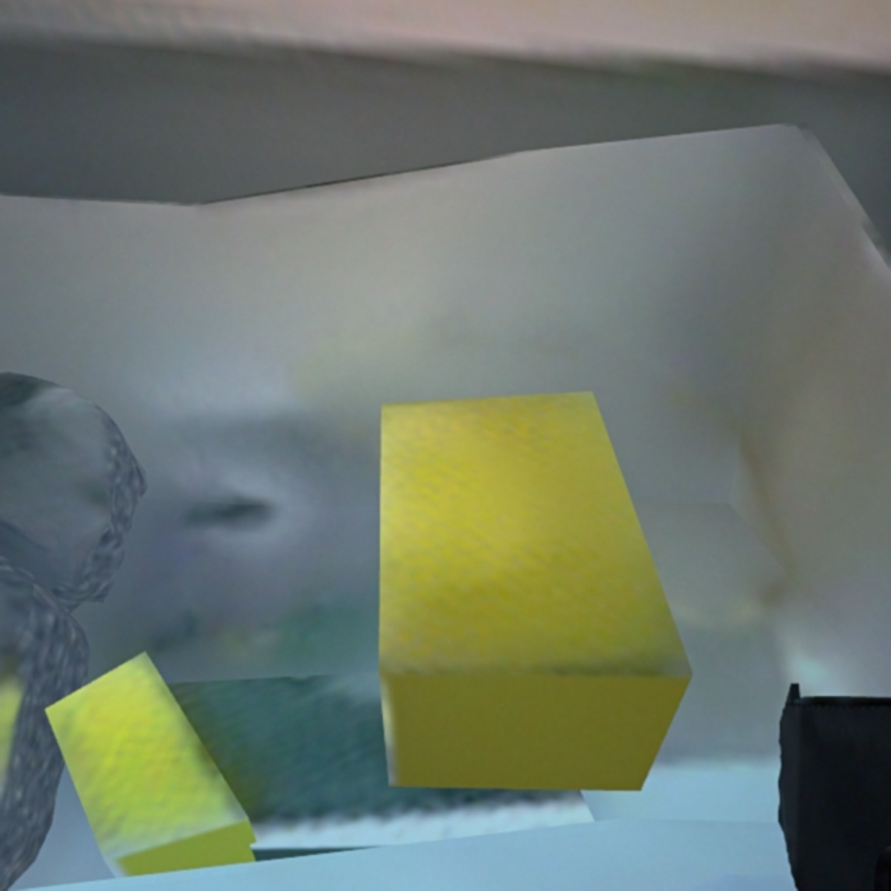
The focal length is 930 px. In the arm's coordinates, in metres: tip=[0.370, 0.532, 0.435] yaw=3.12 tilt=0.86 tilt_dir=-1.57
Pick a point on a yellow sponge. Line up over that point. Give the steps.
Yellow sponge: at (556, 696)
Spot straight below the gripper: below the picture
Offset right in the picture: about 0.028 m
Offset up in the picture: about 0.052 m
Picture right, in the arm's axes = (cos(yaw), sin(yaw)) = (cos(3.12), sin(3.12)) = (-1.000, 0.022)
Picture up, in the arm's axes = (-sin(yaw), cos(yaw)) = (-0.022, -1.000)
Move = offset right * picture right + offset up * picture up = 0.028 * (-1.000, 0.022) + 0.052 * (-0.022, -1.000) = (-0.029, -0.051) m
New position = tip + move = (0.370, 0.532) + (-0.029, -0.051) = (0.341, 0.481) m
Distance to move = sqrt((-0.029)^2 + (-0.051)^2) = 0.059 m
Lined up already (within 0.02 m)? 0.059 >= 0.02, so no
